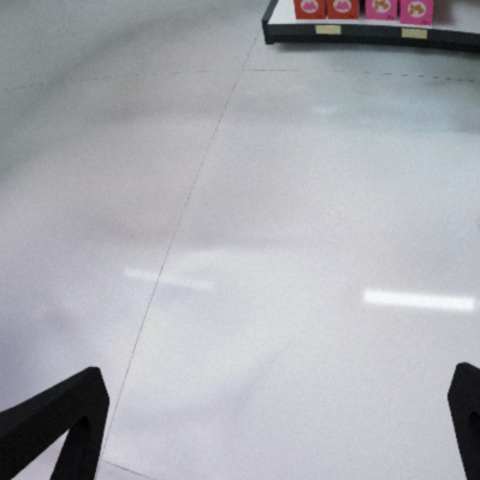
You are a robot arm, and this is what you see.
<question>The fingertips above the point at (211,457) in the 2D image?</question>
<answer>Yes.</answer>
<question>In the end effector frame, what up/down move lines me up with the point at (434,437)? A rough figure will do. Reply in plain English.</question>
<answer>Nudge it 31 cm down.</answer>
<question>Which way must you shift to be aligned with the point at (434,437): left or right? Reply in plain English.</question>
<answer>Right, judging by the image.</answer>
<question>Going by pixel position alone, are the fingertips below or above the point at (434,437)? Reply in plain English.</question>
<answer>In the 2D image, the fingertips are above the point at (434,437).</answer>
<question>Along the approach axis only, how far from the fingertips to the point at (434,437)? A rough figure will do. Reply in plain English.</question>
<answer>That'd be 22 cm.</answer>
